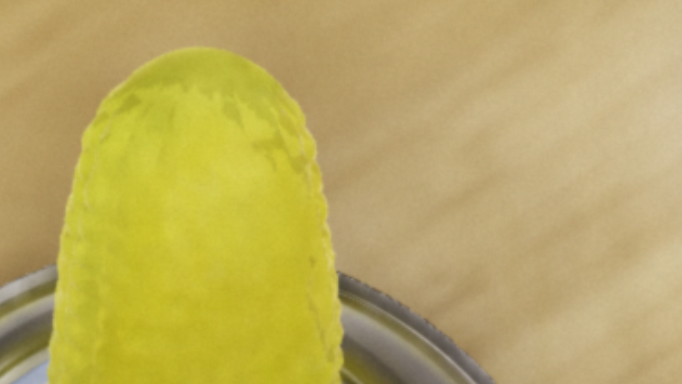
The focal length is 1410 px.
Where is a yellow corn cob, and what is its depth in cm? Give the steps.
Position in the image: (199, 257)
Endpoints: (49, 343), (341, 351)
Size in pixels = sqrt((341 - 49)^2 + (351 - 343)^2) = 292 px
Real size: about 3.8 cm
Depth = focal length * real size / size in pixels = 1410 * 3.8 / 292 = 18.3 cm
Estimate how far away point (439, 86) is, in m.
0.270
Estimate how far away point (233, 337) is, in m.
0.170
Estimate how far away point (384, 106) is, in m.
0.269
